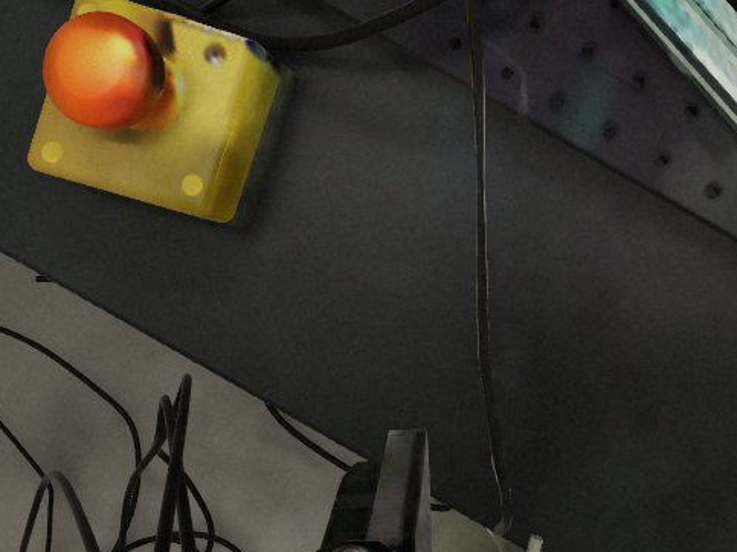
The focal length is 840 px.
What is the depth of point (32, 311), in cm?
110.5
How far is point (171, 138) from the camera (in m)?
0.315
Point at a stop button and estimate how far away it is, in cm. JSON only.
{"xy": [157, 77], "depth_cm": 28.6}
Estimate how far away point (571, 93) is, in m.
0.360
